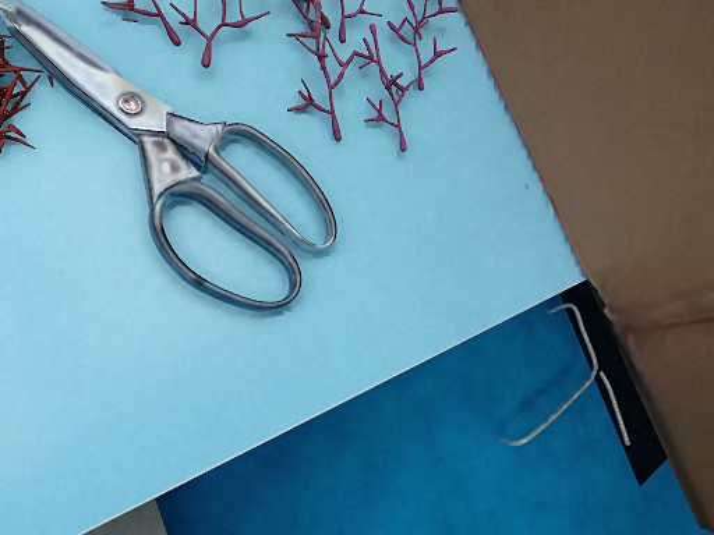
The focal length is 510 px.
Is the twig at pixel <388, 82> nearer to the camera than the silver scissors at pixel <101, 89>, or the other way round?
The silver scissors.

distance camera the surface at <253, 233>
266 millimetres.

What depth would a depth sensor at the camera report for the surface at <393, 471>?
1100 millimetres.

what depth is the surface at <614, 468> at
1447 millimetres.

Please report how much more distance separates the camera from the surface at <290, 531> than from the surface at <282, 9>.
622 millimetres.

From the viewpoint of this shot, is the surface at <165, 397> under 100 millimetres away?
Nope.

If I drew a straight line from the twig at pixel <388, 82> to the silver scissors at pixel <101, 89>, how long would it be?
177 millimetres.

What is the Euclidean distance between the surface at <290, 531> and the surface at <253, 233>?
866 millimetres.

